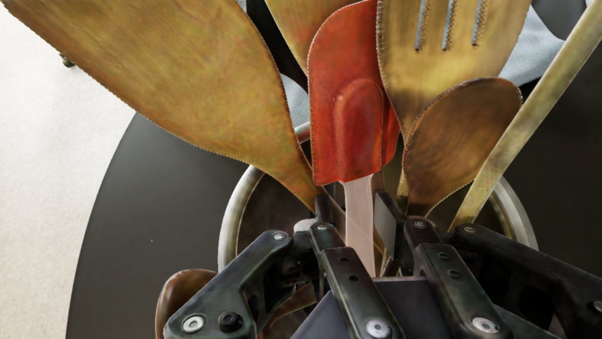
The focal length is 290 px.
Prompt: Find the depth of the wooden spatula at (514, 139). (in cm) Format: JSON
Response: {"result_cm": 8}

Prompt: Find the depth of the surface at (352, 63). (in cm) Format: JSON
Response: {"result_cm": 12}

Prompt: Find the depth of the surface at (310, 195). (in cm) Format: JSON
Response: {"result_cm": 17}

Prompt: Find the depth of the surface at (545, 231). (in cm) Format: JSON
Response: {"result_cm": 27}

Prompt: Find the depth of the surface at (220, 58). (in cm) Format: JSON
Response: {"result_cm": 12}

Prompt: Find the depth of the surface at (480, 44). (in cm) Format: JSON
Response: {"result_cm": 12}

